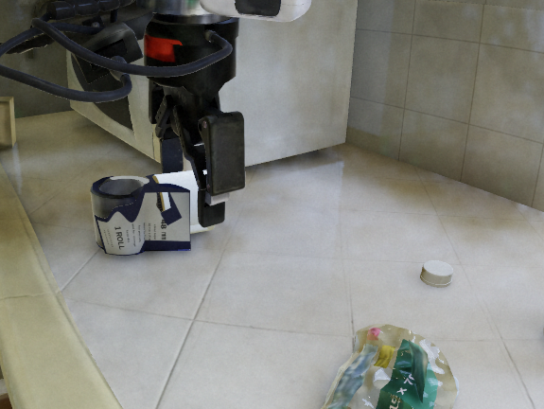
Please verify whether the lens is less than 20 centimetres from point (149, 335). -> No
Please verify whether the lens is less than 70 centimetres from point (476, 307). -> Yes
Please verify whether the lens is less than 28 centimetres from point (68, 245). -> No
Please verify whether the lens is less than 30 centimetres from point (65, 263). -> No
Please verify whether the lens is less than 100 centimetres from point (315, 19). -> Yes
Please verify whether the lens is less than 60 centimetres from point (501, 253). -> Yes
Work out how far point (65, 263) is from point (315, 19). (Unit: centimeters) -> 42.6 centimetres
What's the distance to point (161, 187) from the camera position (centimeters)? -> 37.4 centimetres
